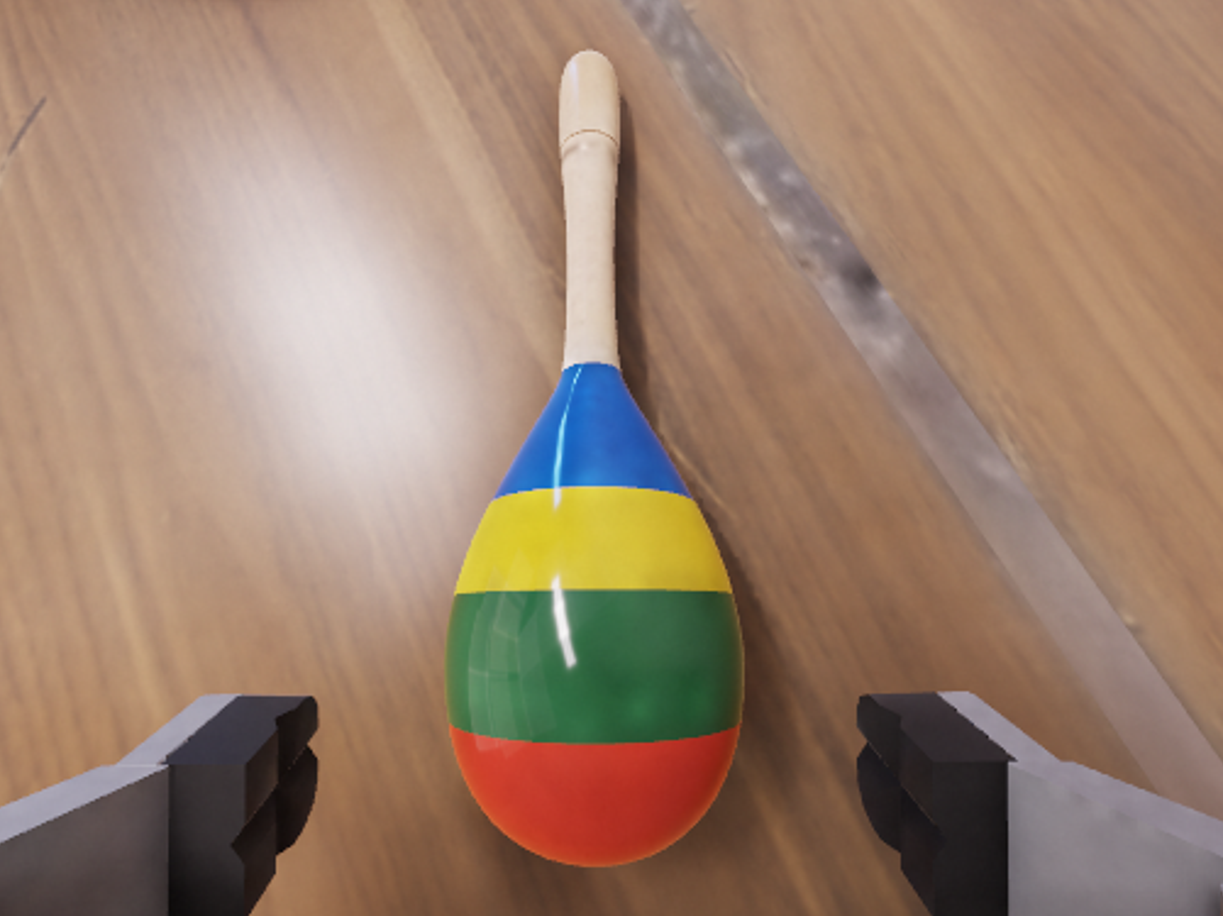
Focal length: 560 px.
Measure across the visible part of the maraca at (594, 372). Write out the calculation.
Physical size ≈ 18.0 cm
Opposite edges: (594, 51), (594, 866)
Size in pixels = 866 - 51 = 815 px
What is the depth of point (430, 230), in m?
0.164
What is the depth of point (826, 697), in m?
0.132
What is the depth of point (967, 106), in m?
0.178
